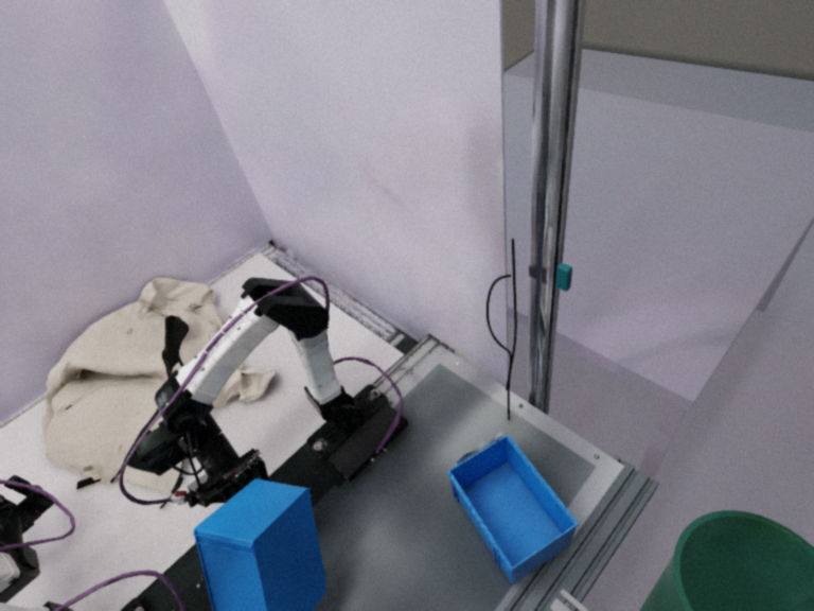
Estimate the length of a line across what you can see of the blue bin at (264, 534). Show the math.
True span ≈ 17.4 cm
Opposite edges: (200, 559), (317, 538)
Apparent span = sqrt((317 - 200)^2 + (559 - 538)^2) = 119 px
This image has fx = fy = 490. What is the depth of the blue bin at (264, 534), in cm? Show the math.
Distance from the camera = focal length * true span / apparent span = 490 * 17.4 / 119 = 71.6 cm
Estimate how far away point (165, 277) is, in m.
1.49
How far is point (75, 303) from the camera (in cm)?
134.0
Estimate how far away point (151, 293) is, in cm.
144.3
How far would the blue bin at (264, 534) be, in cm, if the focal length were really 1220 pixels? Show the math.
Distance from the camera = focal length * true span / apparent span = 1220 * 17.4 / 119 = 178.4 cm
